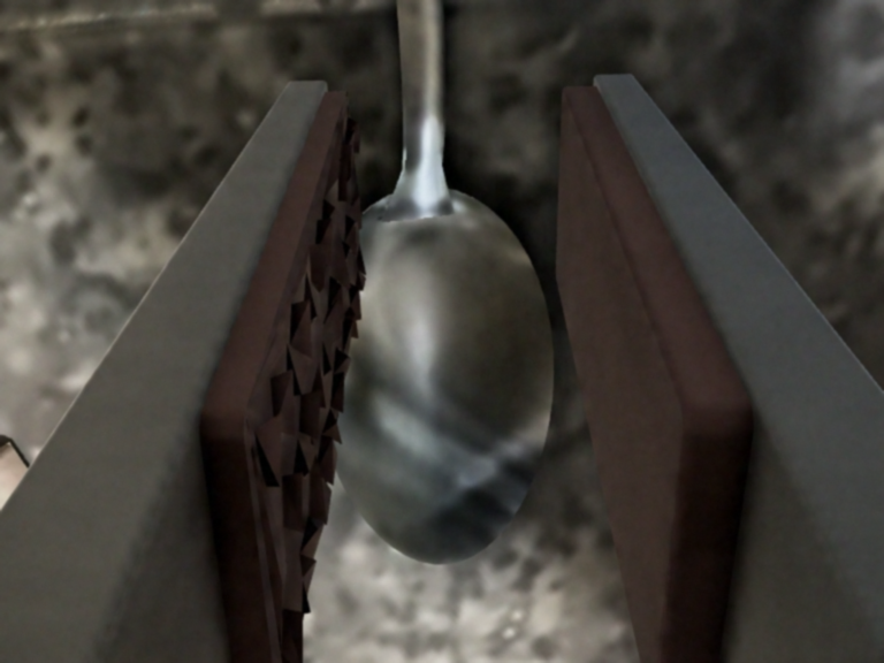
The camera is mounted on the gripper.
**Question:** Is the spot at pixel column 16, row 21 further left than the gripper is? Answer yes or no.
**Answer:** yes

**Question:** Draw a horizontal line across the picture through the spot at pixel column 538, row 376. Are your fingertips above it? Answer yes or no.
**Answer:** yes

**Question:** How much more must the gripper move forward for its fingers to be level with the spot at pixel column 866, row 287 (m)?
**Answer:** 0.016m

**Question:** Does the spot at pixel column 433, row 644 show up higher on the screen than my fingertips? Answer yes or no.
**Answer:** no

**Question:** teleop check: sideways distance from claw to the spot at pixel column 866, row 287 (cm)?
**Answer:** right: 4.8cm

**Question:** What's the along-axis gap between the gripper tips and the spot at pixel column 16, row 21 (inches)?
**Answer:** 0.9in

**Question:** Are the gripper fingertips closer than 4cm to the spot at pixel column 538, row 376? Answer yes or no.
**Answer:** yes

